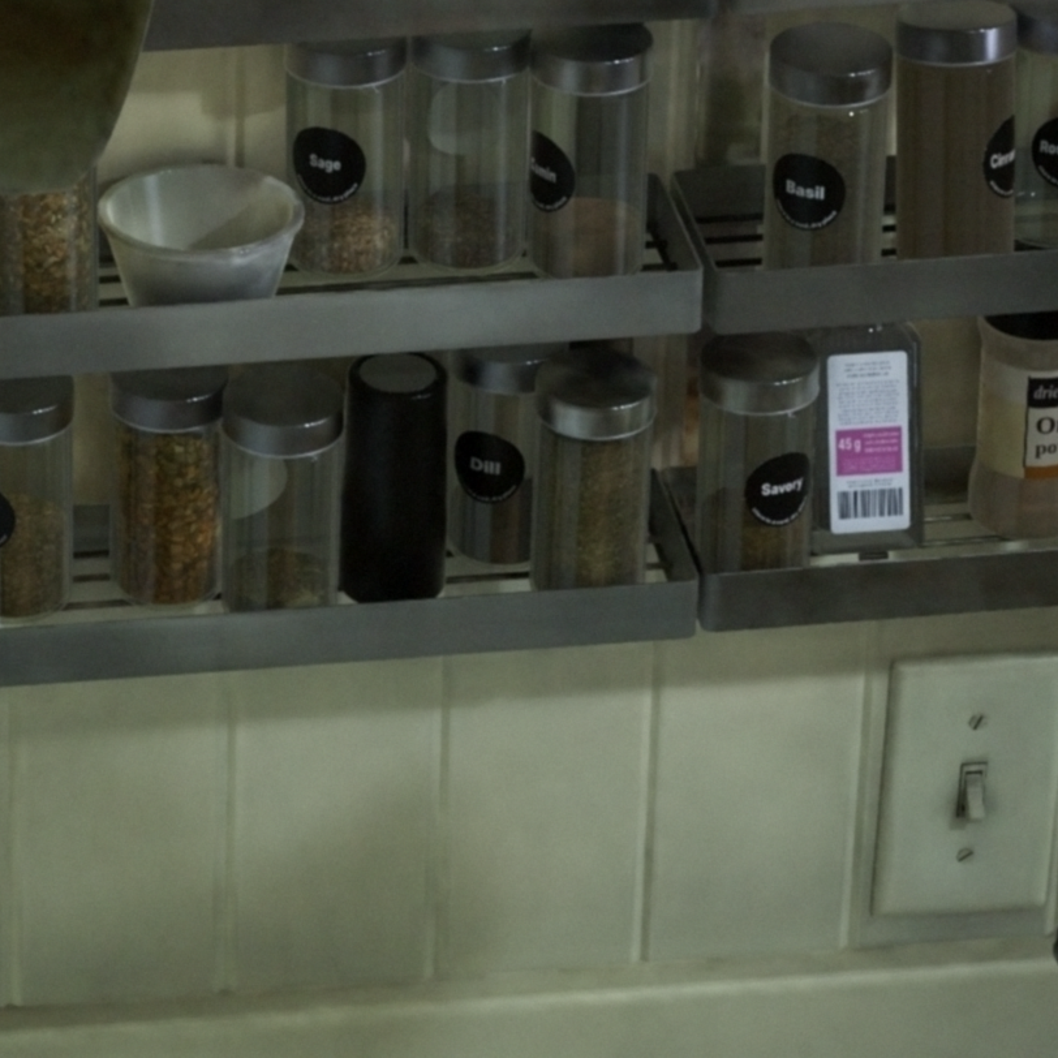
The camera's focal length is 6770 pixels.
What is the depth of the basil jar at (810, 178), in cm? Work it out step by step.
Actual size: about 4.3 cm
Opposite edges: (766, 177), (884, 182)
Apparent size = sqrt((884 - 766)^2 + (182 - 177)^2) = 118 px
Depth = focal length * actual size / apparent size = 6770 * 4.3 / 118 = 246.7 cm
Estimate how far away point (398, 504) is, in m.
2.484
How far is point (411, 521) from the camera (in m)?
2.489
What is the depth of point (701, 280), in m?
2.440
